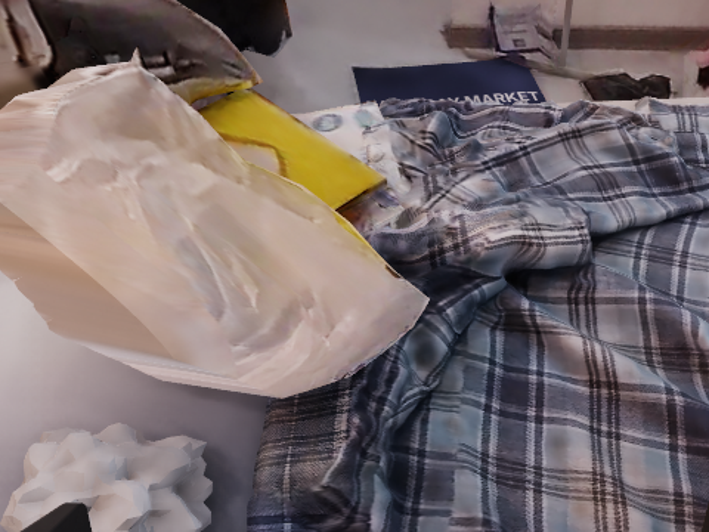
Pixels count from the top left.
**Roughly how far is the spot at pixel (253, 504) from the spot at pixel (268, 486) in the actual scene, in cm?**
It comes to 1.6 cm.

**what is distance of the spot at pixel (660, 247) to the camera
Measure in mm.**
Around 527 mm.

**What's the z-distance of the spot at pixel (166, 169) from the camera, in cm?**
The camera is 47.8 cm from the spot at pixel (166, 169).

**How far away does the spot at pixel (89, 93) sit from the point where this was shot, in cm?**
Close to 49.1 cm.

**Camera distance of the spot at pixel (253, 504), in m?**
0.406 m.

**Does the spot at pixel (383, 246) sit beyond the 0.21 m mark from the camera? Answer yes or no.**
Yes

